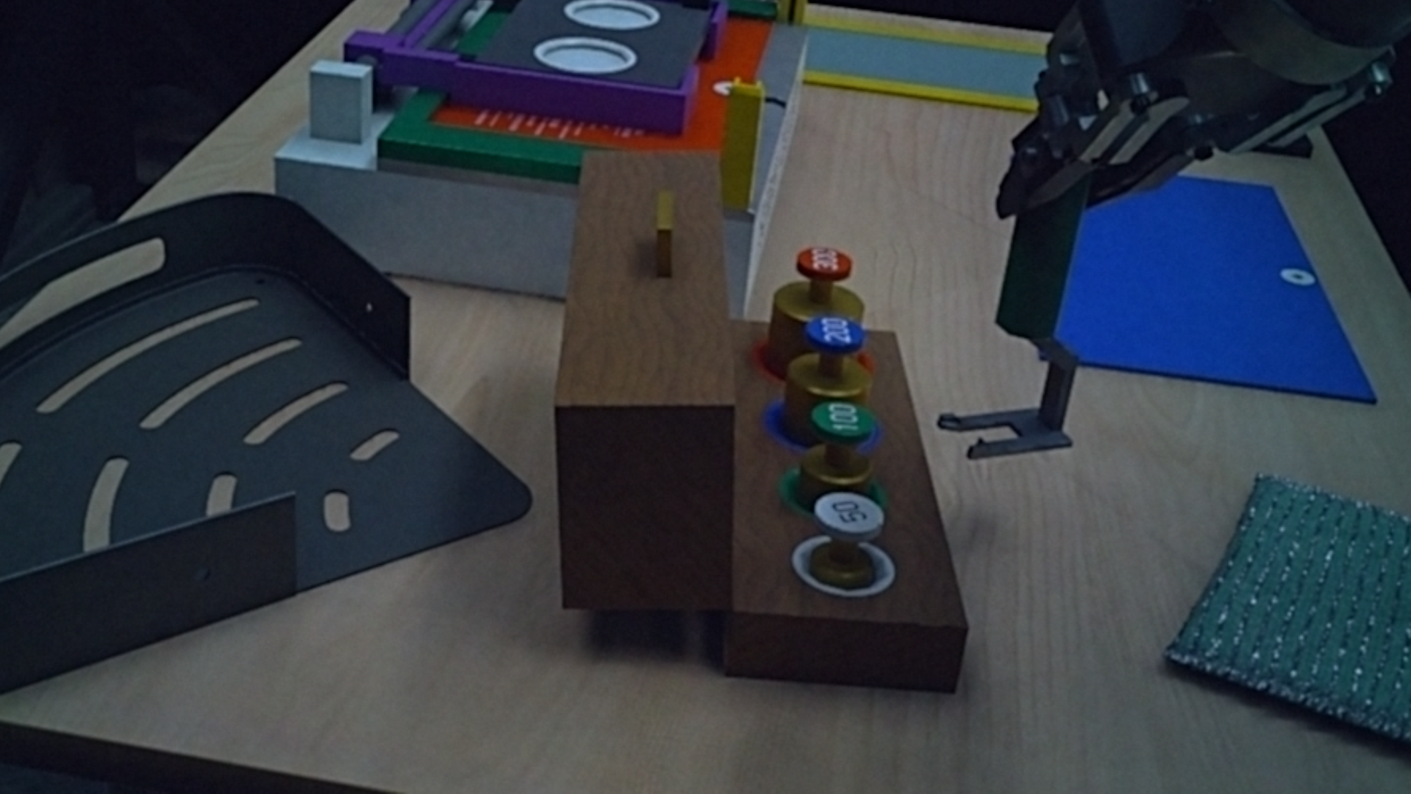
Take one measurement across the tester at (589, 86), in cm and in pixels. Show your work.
True size ≈ 21.5 cm
Opposite edges: (342, 50), (796, 116)
Size in pixels = √((796 - 342)² + (116 - 50)²) = 459 px
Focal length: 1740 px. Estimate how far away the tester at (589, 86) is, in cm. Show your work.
Depth = focal length × true size / size in pixels = 1740 × 21.5 / 459 = 81.5 cm
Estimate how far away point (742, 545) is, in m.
0.558
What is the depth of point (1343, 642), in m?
0.556
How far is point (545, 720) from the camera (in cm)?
51.6
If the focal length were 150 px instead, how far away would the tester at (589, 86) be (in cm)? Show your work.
Depth = focal length × true size / size in pixels = 150 × 21.5 / 459 = 7.0 cm
